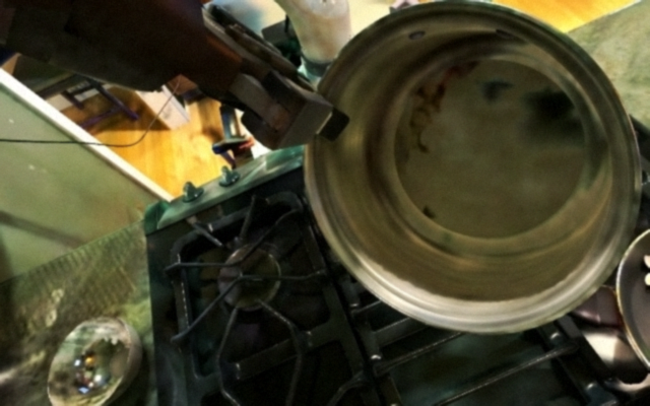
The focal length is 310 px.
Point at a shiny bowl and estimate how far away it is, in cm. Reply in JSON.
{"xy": [104, 341], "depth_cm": 47.2}
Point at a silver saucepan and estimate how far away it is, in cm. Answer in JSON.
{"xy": [512, 154], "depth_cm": 21.9}
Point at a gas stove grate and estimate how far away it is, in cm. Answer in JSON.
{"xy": [370, 342], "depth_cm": 38.2}
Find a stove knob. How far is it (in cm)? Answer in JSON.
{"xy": [188, 192], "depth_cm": 58.8}
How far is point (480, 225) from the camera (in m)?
0.250
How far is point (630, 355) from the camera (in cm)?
34.4
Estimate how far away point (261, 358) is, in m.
0.400
